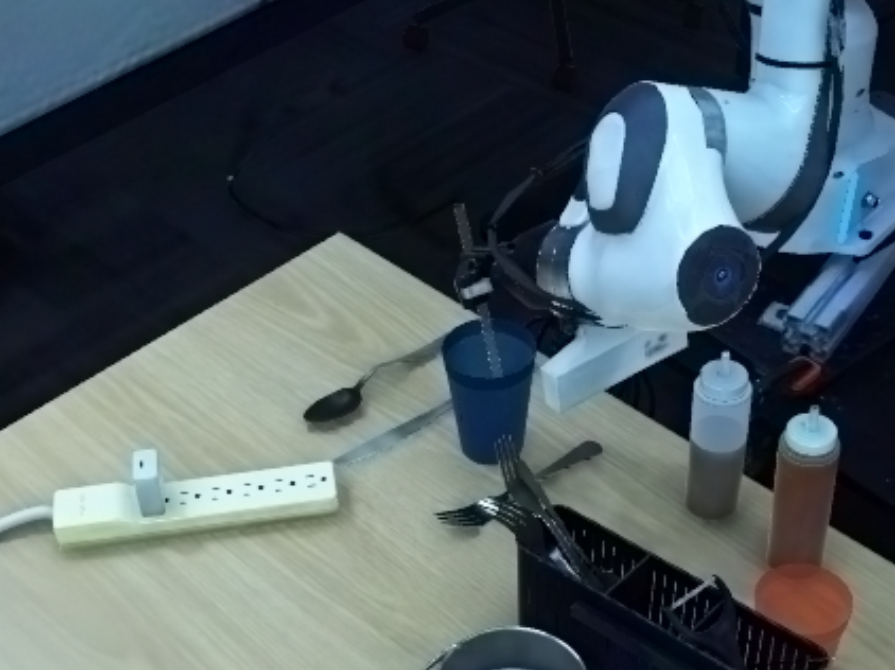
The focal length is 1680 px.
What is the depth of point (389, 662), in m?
1.390
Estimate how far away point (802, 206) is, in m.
1.230
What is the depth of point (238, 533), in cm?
151.3
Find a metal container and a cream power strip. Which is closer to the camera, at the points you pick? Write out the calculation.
Metal container: pixel (543, 668), depth: about 135.8 cm
Cream power strip: pixel (200, 501), depth: about 151.0 cm
Comparison: 135.8 < 151.0
Answer: metal container
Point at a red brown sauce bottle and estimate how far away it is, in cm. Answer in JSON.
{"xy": [800, 512], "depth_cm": 136.5}
